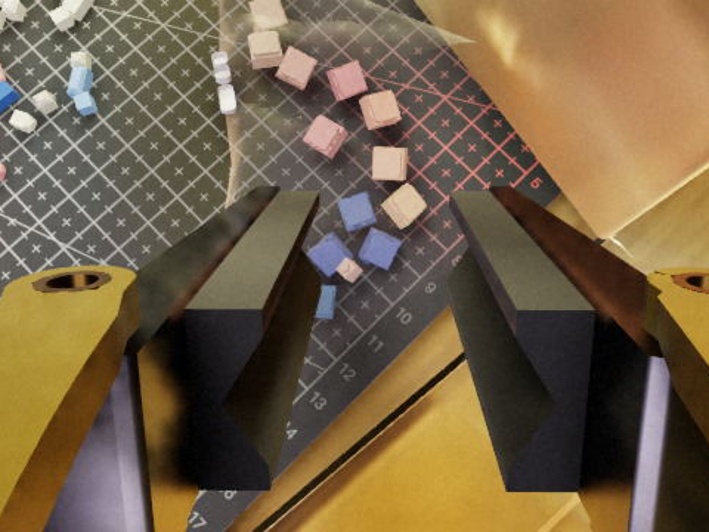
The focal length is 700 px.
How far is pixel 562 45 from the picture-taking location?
14.1cm

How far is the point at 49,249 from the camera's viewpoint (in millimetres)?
182

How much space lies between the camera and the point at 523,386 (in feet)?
0.256

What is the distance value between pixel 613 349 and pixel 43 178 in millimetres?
166

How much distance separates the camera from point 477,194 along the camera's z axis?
12.7 centimetres

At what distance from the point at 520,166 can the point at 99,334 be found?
0.154m

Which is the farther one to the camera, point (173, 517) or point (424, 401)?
point (424, 401)

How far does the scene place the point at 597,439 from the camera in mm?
65

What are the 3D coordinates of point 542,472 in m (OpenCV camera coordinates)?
(0.019, 0.021, 0.071)

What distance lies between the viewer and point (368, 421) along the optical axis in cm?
17.6

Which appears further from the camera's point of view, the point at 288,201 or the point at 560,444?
the point at 288,201

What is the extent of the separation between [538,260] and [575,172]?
0.094m

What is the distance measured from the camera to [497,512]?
0.560ft

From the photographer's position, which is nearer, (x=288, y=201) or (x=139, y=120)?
(x=288, y=201)

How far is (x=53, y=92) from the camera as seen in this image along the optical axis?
0.191 meters

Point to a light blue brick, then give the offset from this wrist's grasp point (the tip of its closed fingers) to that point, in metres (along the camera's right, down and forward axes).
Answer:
(83, 84), offset (-0.078, -0.044, 0.054)

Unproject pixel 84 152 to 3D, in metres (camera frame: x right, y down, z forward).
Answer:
(-0.072, -0.030, 0.187)

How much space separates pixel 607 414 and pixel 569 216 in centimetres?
13.1
